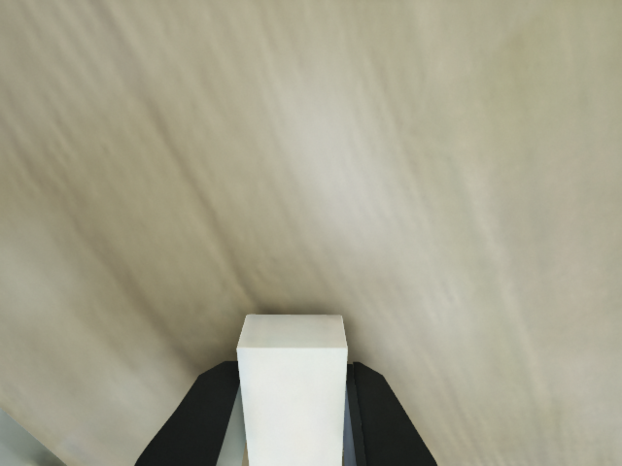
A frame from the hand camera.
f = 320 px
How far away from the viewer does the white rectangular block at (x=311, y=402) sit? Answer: 3.5 in.
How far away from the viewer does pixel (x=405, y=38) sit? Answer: 2.8 in.
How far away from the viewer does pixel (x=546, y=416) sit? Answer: 4.6 in.
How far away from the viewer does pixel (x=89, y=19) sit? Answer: 2.7 in.
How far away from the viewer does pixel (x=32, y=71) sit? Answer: 2.9 in.
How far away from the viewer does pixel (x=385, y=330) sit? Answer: 4.0 in.
